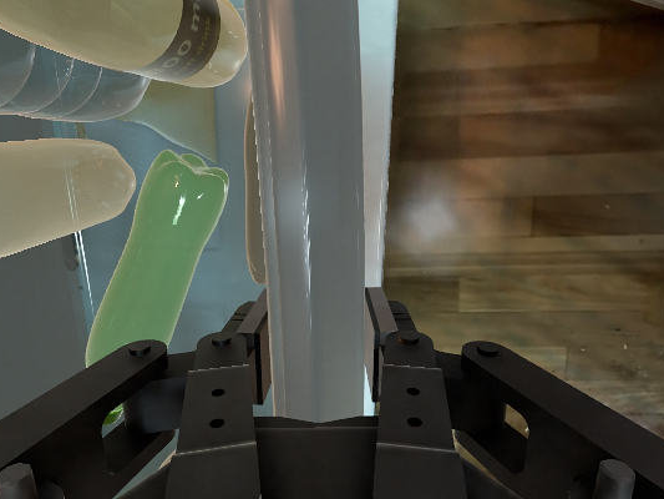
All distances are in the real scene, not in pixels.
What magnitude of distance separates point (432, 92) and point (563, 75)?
11.6 centimetres

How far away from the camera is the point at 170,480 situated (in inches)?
2.35

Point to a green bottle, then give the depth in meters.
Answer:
[193,196], 0.295 meters

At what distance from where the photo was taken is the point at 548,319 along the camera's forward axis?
1.530 ft

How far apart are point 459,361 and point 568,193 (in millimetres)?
382

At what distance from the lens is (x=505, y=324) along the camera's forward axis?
1.548ft

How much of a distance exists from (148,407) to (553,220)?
1.403 feet

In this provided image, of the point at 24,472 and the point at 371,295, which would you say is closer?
the point at 24,472

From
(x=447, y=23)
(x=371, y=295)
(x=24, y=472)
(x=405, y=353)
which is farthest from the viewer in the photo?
(x=447, y=23)

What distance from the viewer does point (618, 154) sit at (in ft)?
1.373

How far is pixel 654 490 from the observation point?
69mm

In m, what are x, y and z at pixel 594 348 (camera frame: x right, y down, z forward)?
(0.275, 0.104, 0.470)

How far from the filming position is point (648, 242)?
0.437 meters

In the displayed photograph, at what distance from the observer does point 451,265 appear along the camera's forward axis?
460 mm

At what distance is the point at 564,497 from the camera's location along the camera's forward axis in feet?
0.279

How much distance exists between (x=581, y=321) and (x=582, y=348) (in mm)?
31

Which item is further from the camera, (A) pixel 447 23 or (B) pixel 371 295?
(A) pixel 447 23

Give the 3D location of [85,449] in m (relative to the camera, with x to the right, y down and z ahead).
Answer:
(-0.048, 0.039, 0.088)
